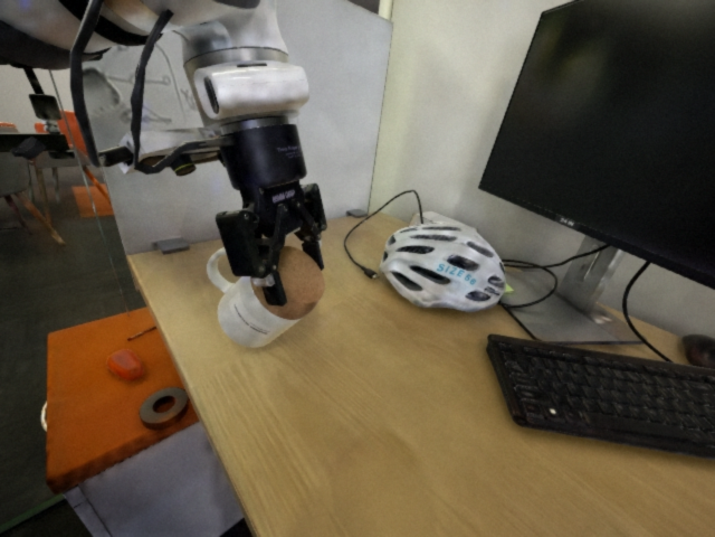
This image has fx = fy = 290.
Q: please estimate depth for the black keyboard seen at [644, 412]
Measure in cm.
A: The black keyboard seen at [644, 412] sits about 35.2 centimeters away.
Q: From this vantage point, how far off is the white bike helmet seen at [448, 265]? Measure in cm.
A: The white bike helmet seen at [448, 265] sits about 49.2 centimeters away.
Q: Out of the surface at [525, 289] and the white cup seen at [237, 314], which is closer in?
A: The white cup seen at [237, 314] is nearer.
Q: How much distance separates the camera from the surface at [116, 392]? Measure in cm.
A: Roughly 55.8 centimeters.
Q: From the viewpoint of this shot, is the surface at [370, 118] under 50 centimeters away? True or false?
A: False
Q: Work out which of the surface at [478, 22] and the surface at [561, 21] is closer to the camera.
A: the surface at [561, 21]
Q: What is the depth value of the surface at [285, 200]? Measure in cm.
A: 29.6 centimeters.
